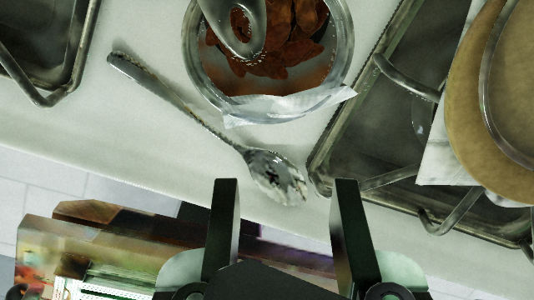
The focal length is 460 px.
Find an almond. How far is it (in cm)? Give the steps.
Position in the image: (274, 42)
Opposite edges: (274, 50), (280, 22)
Apparent size = √((280 − 274)² + (50 − 22)²) = 29 px
Real size ≈ 1.6 cm
Depth = focal length × real size / apparent size = 460 × 1.6 / 29 = 25.4 cm
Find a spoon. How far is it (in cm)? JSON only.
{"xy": [275, 166], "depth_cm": 35.0}
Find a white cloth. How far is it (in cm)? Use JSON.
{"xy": [431, 171], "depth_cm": 30.5}
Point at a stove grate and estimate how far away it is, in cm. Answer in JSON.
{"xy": [15, 76], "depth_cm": 26.6}
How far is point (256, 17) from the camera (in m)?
0.17
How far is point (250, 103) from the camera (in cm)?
24.7
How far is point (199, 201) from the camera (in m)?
0.35
